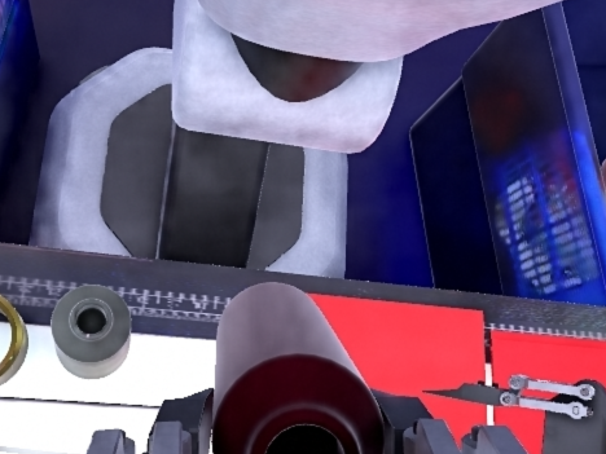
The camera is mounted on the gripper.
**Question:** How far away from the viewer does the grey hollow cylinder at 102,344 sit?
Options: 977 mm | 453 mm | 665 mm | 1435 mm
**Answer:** 453 mm

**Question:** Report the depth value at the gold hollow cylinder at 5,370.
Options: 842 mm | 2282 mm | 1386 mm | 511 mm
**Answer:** 511 mm

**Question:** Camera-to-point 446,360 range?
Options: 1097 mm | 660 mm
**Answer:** 660 mm

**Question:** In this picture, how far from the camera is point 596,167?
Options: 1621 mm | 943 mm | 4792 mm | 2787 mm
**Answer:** 943 mm

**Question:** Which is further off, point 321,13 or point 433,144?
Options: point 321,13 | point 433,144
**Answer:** point 433,144

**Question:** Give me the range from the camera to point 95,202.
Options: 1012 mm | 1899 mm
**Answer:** 1012 mm

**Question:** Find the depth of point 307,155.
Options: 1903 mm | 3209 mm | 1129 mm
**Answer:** 1129 mm

